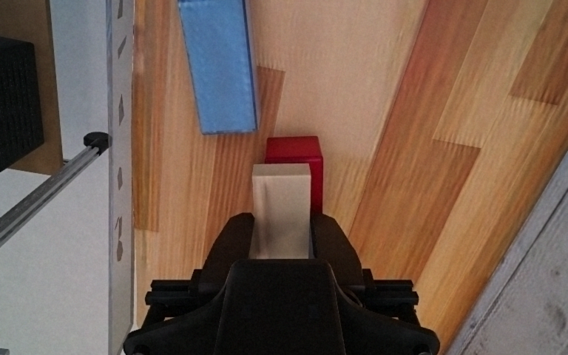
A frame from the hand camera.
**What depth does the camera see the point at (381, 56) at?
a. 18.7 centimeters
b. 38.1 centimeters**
a

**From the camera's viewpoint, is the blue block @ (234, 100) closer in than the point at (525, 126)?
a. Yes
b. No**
a

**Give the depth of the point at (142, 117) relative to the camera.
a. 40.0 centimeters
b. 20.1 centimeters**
b

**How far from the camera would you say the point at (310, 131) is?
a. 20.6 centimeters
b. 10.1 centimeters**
a

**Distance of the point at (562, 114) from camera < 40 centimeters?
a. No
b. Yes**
b

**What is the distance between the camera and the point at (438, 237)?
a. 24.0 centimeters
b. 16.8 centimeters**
a

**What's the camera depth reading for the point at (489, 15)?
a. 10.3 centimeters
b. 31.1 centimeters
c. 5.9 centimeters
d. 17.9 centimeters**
d

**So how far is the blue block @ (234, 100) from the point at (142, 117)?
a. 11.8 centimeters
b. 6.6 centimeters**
b

